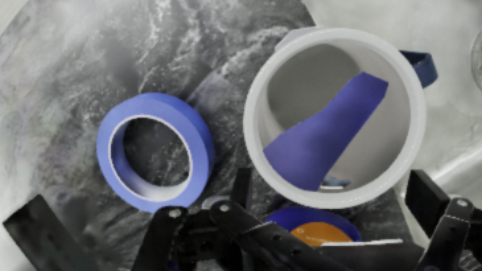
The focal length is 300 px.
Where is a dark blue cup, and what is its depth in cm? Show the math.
Location: (345, 115)
Edges: (293, 200), (375, 35)
Size in the image = √((375 − 293)² + (200 − 35)²) = 184 px
Actual size ≈ 9.2 cm
Depth = focal length × actual size / size in the image = 300 × 9.2 / 184 = 15.0 cm
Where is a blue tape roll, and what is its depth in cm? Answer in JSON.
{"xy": [193, 143], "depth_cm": 23.1}
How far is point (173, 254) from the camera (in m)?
0.084
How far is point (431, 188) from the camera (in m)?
0.130
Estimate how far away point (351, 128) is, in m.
0.148
